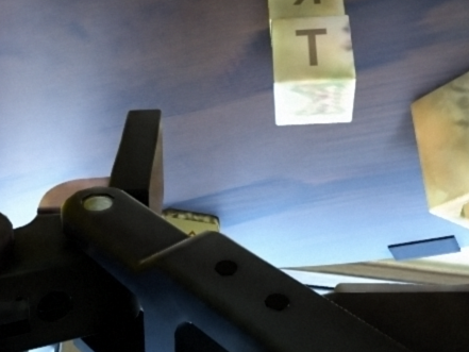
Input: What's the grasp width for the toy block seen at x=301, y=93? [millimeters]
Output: around 30 millimetres
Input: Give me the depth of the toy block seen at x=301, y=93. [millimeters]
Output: around 267 millimetres
